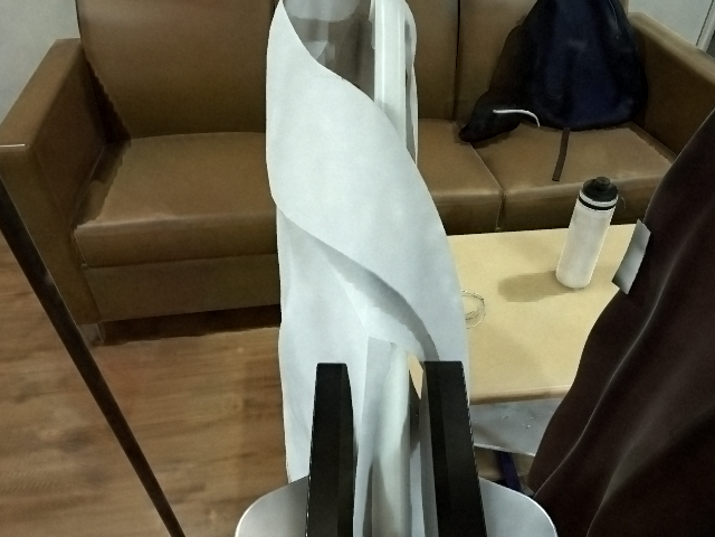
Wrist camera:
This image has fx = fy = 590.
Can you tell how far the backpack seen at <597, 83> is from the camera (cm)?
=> Somewhere near 182.5 cm.
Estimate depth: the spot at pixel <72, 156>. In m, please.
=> 1.616 m from the camera.
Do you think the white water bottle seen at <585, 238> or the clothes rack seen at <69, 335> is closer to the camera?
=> The clothes rack sits closer.
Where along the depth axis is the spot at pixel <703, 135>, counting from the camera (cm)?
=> Somewhere near 47.8 cm.
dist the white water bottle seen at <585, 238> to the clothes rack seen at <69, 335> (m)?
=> The distance is about 1.011 m.
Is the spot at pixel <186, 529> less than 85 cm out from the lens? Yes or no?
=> No
